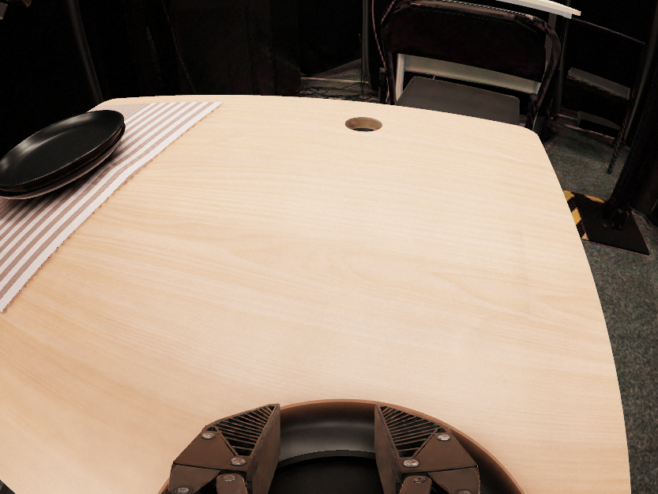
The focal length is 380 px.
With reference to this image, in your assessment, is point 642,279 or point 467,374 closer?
point 467,374

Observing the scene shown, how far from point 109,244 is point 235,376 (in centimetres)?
19.3

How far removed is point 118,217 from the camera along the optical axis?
1.131ft

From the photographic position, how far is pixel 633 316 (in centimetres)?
89.7

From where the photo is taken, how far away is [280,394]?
21.1 centimetres

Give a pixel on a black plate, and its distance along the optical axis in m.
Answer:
[43, 150], 0.439 m

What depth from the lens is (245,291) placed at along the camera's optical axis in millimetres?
272

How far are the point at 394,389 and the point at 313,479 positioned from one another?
3.07 inches

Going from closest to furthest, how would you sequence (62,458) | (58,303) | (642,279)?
(62,458)
(58,303)
(642,279)

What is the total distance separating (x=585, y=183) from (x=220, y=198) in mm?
1700

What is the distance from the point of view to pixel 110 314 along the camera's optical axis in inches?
9.99

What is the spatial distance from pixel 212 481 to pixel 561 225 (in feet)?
1.18

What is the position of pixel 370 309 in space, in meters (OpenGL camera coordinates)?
(0.029, -0.043, -0.258)

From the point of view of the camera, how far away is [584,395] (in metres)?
0.20

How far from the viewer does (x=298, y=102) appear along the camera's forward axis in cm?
55.4

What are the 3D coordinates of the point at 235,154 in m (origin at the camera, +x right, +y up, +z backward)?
(-0.110, 0.109, -0.430)

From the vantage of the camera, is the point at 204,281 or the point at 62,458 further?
the point at 204,281

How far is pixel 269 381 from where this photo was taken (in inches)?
8.55
